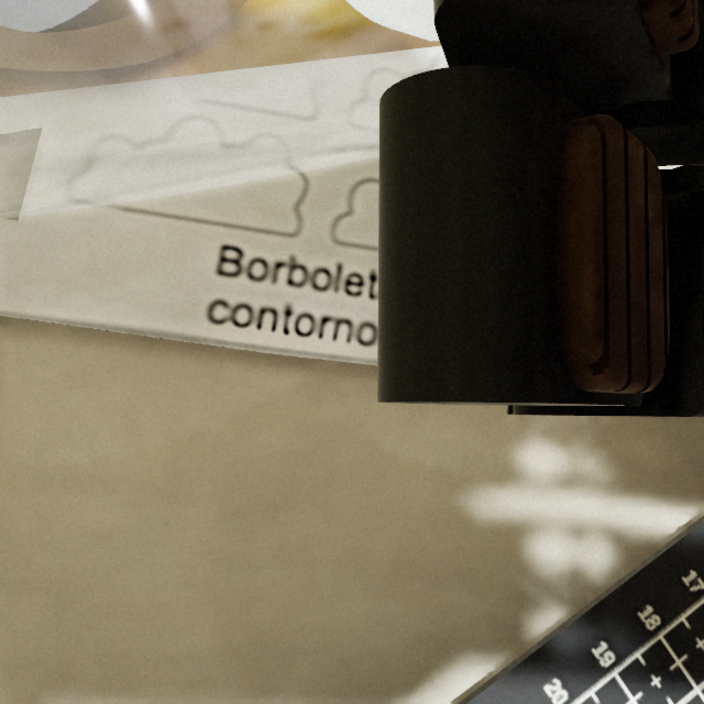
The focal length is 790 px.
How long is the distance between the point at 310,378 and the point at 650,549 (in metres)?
0.065

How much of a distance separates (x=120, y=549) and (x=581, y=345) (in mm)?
98

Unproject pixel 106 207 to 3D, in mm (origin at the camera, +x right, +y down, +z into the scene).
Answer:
(-43, -25, 136)

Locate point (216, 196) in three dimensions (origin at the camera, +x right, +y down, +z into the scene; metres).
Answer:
(-0.024, -0.028, 0.140)

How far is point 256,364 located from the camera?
0.135 metres

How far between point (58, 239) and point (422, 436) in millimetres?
71

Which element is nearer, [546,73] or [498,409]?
[546,73]

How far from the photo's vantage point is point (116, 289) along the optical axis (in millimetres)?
133

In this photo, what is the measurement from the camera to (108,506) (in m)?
0.126

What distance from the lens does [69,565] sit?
4.83 inches

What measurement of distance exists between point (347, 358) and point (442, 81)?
0.300 ft

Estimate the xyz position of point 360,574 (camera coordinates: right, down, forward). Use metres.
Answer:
(0.001, 0.036, 0.128)

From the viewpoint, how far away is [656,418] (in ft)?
0.465

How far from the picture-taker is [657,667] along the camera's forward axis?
0.128 metres

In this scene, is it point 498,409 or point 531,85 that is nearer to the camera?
point 531,85

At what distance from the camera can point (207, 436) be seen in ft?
0.428

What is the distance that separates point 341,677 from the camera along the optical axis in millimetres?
124

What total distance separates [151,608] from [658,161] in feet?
0.316

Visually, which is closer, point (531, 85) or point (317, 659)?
point (531, 85)

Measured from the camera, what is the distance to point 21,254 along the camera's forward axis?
13.2 centimetres
